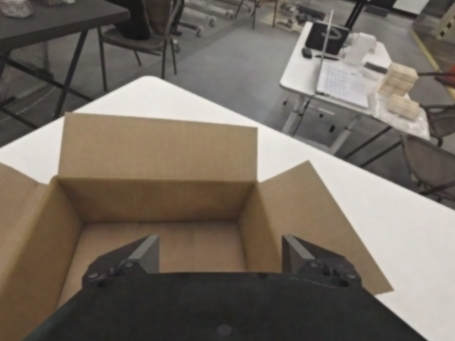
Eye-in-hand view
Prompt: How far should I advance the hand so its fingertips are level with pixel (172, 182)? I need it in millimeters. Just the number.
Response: 90

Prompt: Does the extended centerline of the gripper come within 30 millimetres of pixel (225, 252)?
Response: no

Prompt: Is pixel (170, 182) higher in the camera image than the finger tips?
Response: yes

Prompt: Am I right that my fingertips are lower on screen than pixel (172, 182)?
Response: yes

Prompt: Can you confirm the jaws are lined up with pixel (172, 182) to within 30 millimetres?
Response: no

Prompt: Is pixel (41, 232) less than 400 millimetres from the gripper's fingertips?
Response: yes

